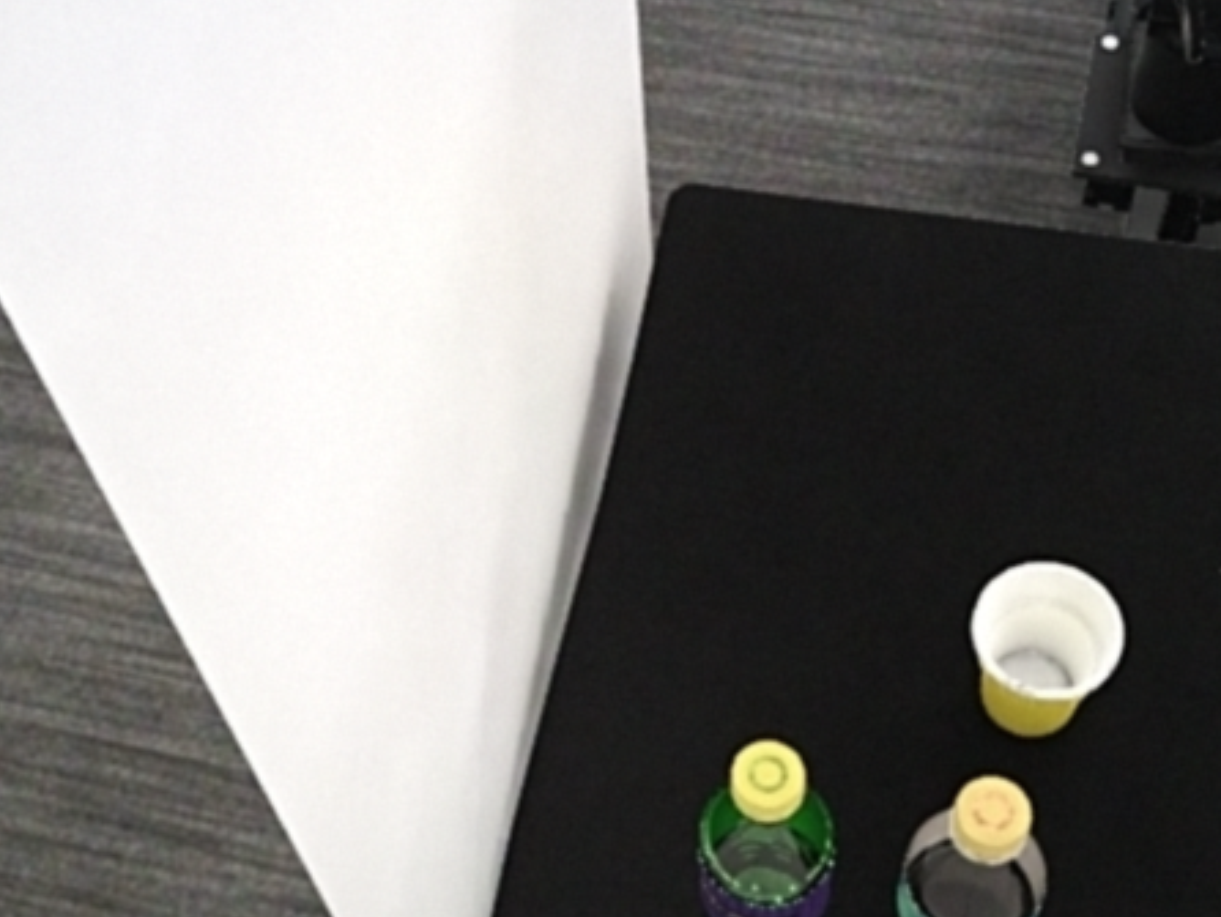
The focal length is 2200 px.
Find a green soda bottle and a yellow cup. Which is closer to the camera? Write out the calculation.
Green soda bottle: at (770, 838), depth ≈ 94.5 cm
Yellow cup: at (1038, 606), depth ≈ 115.1 cm
Comparison: 94.5 < 115.1
Answer: green soda bottle
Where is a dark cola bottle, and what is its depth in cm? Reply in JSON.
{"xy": [995, 893], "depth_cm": 93.5}
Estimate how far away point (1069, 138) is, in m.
2.261
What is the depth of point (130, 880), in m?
1.975
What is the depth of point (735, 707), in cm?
119.8
